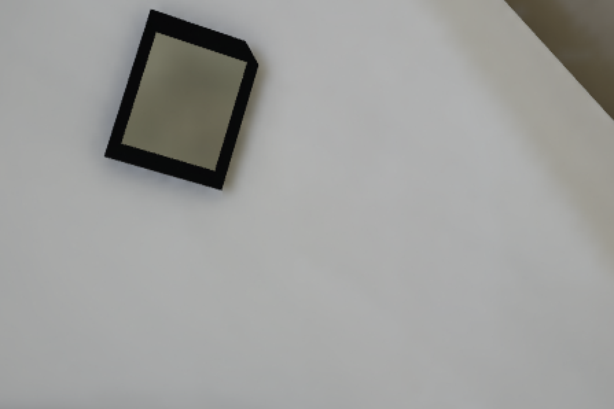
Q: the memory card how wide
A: 24 millimetres.
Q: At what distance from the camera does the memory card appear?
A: 138 millimetres.
